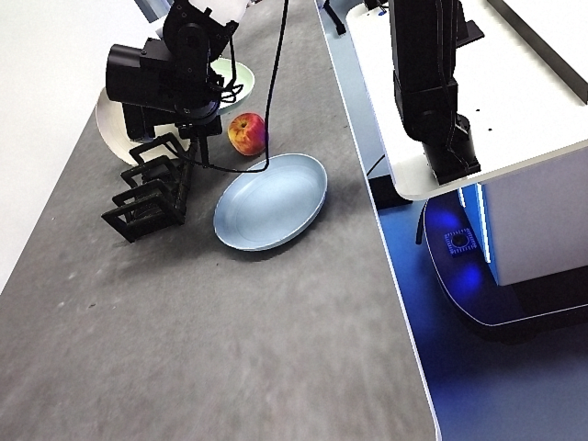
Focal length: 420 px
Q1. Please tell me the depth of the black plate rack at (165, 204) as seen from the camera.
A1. approx. 71.1 centimeters

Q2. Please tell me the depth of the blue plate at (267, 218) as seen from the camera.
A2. approx. 65.9 centimeters

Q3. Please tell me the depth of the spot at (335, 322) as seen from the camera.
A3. approx. 49.8 centimeters

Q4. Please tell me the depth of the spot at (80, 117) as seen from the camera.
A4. approx. 128.8 centimeters

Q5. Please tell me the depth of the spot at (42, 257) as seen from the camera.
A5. approx. 88.1 centimeters

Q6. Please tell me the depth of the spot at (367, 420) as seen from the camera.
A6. approx. 41.4 centimeters

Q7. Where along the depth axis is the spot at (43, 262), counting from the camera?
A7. approx. 86.8 centimeters

